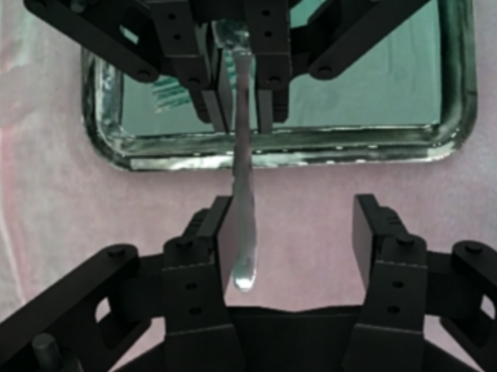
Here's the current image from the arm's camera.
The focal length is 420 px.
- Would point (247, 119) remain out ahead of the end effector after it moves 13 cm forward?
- no
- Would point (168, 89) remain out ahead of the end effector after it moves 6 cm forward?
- yes
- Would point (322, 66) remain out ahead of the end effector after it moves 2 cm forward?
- no
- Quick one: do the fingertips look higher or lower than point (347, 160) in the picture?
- lower
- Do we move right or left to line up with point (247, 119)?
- left
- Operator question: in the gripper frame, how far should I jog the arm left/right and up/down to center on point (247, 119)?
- left by 2.3 cm, up by 2.8 cm
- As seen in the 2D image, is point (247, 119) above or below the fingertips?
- above
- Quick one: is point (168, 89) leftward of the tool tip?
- yes
